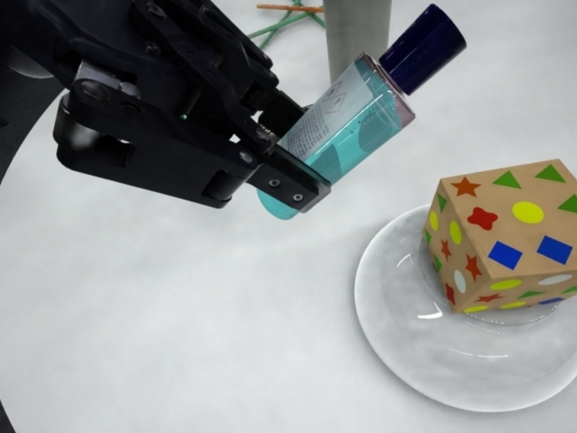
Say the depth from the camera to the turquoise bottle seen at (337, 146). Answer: 12.8 centimetres.
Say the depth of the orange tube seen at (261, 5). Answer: 60.3 centimetres.
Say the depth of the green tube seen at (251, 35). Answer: 53.1 centimetres.
